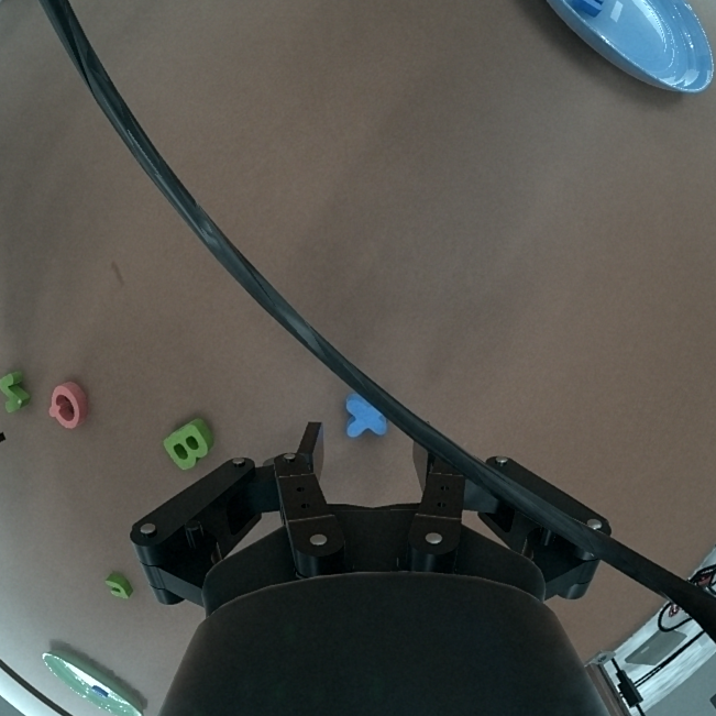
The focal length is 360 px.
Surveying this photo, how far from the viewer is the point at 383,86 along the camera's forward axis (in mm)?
174

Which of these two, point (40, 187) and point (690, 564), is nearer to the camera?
point (40, 187)

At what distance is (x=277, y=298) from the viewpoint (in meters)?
0.084

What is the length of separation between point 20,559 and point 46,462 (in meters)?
0.229

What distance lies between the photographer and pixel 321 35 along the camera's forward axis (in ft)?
0.544

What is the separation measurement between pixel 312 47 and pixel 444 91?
0.293ft

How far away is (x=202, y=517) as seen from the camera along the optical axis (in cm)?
9.5

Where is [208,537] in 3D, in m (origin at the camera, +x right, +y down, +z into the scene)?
(-0.044, 0.054, 0.092)

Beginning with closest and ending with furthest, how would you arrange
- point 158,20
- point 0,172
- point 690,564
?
point 158,20
point 0,172
point 690,564

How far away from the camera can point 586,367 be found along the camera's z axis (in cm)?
20.9

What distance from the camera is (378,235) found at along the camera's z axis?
7.64 inches

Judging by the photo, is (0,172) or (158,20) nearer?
(158,20)

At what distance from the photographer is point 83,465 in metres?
0.228

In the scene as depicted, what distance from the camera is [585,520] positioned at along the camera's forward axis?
83mm

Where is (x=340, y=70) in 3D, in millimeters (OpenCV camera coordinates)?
(-11, -176, 172)

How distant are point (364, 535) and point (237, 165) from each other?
7.95 inches

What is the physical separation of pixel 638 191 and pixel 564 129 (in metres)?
0.072
